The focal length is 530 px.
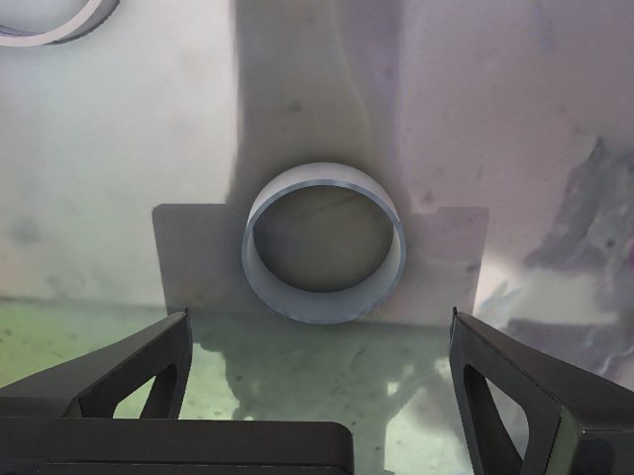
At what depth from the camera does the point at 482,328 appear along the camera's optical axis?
143 mm

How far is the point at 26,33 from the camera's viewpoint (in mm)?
175

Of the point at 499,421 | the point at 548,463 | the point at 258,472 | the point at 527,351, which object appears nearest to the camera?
the point at 258,472

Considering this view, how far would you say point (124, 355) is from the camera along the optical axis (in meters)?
0.120

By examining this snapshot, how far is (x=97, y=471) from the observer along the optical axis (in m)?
0.078

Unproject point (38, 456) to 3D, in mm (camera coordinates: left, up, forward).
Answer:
(43, -33, 81)

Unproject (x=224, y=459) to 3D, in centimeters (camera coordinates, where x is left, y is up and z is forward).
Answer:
(1.4, -3.4, 8.0)

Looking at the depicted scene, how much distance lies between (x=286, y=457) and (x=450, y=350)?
0.314 feet

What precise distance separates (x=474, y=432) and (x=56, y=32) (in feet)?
0.556

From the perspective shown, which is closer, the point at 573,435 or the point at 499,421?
the point at 573,435

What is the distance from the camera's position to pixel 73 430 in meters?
0.085

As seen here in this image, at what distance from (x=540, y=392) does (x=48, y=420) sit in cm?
8.9

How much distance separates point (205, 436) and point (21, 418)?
0.032m

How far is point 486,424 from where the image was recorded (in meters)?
0.143

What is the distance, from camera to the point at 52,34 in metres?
0.164

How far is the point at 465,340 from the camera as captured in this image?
14.7 centimetres

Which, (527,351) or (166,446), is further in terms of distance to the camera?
(527,351)
